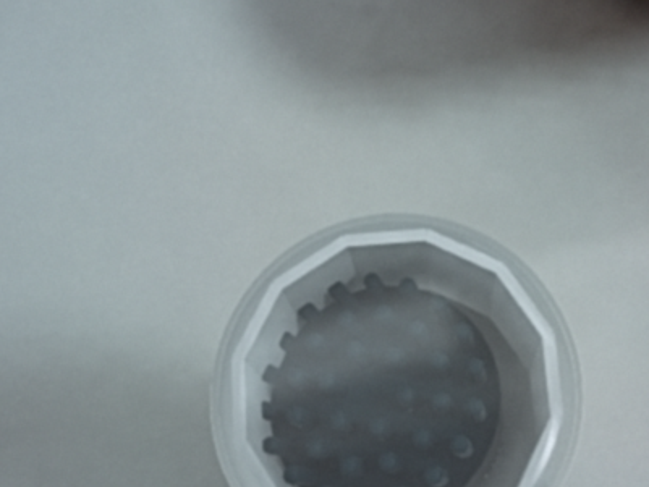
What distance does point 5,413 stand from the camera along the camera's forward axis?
11.02 inches

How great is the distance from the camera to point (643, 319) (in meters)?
0.270

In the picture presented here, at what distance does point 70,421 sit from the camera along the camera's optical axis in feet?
0.911

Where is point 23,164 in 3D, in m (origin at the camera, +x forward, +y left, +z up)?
(0.298, 0.074, 0.020)

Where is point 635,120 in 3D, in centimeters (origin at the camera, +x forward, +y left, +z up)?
(28.4, -7.7, 3.0)

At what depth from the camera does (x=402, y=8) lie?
11.78 inches

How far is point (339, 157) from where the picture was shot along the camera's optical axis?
289 mm

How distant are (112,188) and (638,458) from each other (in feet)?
0.464

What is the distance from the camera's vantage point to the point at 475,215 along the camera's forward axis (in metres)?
0.281

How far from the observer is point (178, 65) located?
30.1 centimetres

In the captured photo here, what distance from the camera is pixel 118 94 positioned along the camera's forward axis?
0.300m

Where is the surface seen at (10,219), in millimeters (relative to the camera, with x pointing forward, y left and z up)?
(294, 76, 6)

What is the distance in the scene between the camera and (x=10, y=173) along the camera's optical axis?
0.975ft
